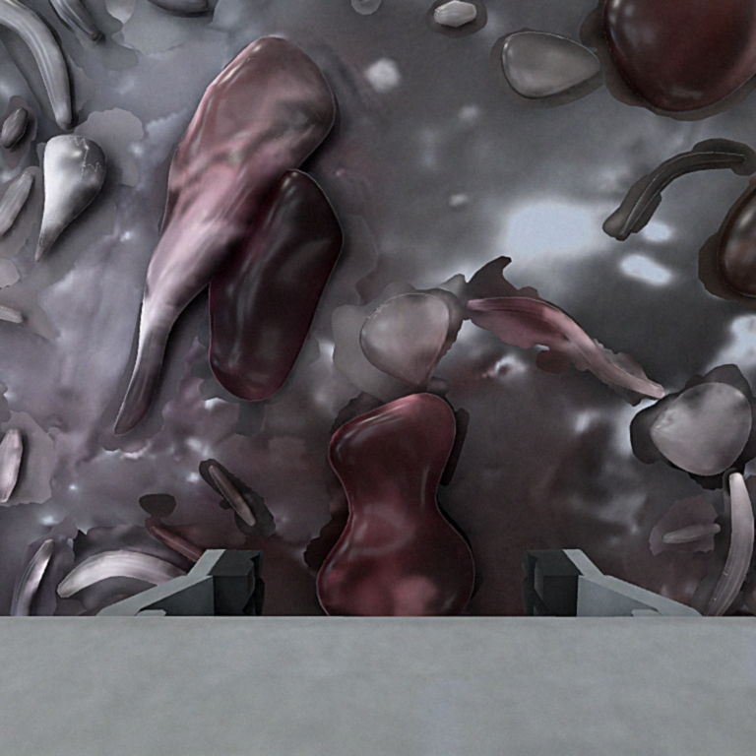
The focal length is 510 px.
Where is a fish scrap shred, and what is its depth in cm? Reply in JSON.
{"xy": [35, 598], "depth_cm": 18.0}
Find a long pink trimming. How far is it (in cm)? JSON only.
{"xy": [214, 175], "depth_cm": 15.1}
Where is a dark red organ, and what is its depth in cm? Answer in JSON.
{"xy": [402, 453], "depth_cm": 16.3}
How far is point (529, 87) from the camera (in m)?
0.160
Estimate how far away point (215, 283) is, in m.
0.161
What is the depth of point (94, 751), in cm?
6.0
